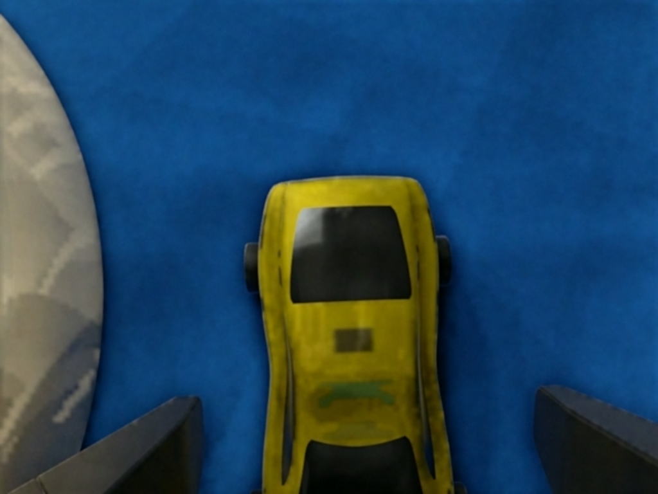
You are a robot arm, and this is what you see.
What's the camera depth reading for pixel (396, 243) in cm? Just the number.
11.0
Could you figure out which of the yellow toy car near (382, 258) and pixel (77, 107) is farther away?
pixel (77, 107)
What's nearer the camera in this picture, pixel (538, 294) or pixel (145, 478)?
pixel (145, 478)
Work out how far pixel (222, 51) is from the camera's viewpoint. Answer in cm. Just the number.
13.7
